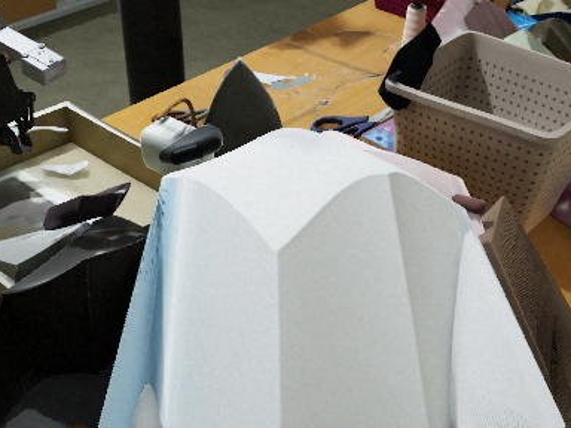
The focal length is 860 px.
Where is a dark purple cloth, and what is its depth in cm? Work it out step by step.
Pixel: (89, 211)
Edge pixels: (44, 219), (124, 197)
Span in the image = √((124 - 44)² + (219 - 197)²) = 83 px
Real span ≈ 10.1 cm
Distance from the camera = focal length · real span / span in the image = 860 · 10.1 / 83 = 104.7 cm
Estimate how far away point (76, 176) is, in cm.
137.0
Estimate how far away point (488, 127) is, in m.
1.149
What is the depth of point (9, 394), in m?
0.968
